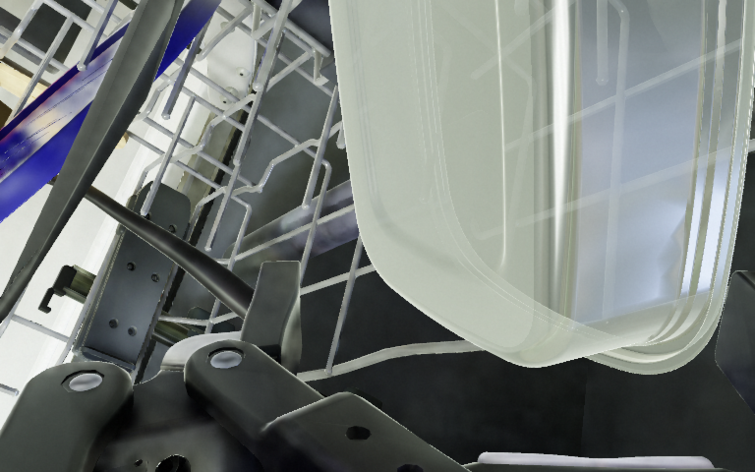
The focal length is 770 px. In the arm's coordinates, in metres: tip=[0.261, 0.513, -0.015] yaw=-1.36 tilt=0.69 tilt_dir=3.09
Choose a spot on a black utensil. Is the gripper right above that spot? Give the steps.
Black utensil: at (228, 283)
Going straight down, the gripper lands at: (530, 100)
Offset right in the picture ≈ -0.139 m
Offset up in the picture ≈ -0.274 m
Picture right, in the arm's axes = (cos(yaw), sin(yaw)) = (cos(-1.36), sin(-1.36)) = (0.209, -0.978)
Picture up, in the arm's axes = (-sin(yaw), cos(yaw)) = (0.978, 0.209)
Move = offset right · picture right + offset up · picture up = -0.139 · (0.209, -0.978) + (-0.274) · (0.978, 0.209) = (-0.297, 0.079) m
Target = tip + move = (0.261, 0.513) + (-0.297, 0.079) = (-0.036, 0.592) m
Length of the move = √((-0.297)² + 0.079²) = 0.307 m
Lined up (within 0.02 m)? 0.307 ≥ 0.02, so no
